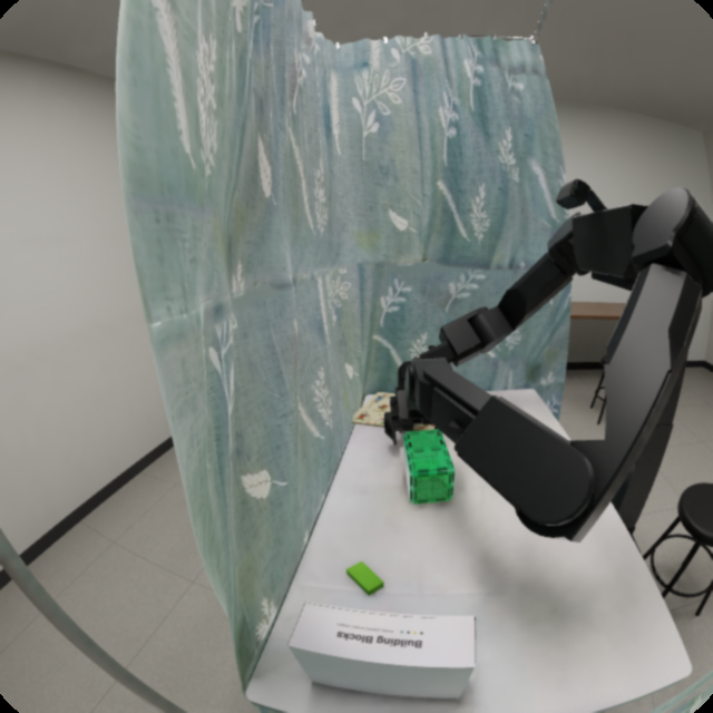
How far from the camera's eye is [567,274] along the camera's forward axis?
2.284 ft

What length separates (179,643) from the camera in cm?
82.2

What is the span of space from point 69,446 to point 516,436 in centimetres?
219.3

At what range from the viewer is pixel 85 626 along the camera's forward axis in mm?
760

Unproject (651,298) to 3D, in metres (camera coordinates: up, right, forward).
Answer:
(0.066, 0.332, 0.275)

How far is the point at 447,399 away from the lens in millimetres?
443

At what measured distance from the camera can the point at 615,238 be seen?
41.3 centimetres

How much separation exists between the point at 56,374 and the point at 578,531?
2.21 meters

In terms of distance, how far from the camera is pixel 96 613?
846mm

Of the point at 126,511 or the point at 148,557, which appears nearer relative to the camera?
the point at 148,557

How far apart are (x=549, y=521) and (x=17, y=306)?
2164 mm

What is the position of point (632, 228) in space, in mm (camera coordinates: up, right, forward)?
(188, 405, 356)

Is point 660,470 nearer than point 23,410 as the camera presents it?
No

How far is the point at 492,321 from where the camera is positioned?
0.87m

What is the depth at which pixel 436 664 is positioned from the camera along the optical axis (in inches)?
8.51

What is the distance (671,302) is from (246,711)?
140.6cm

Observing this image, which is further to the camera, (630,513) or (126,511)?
(126,511)
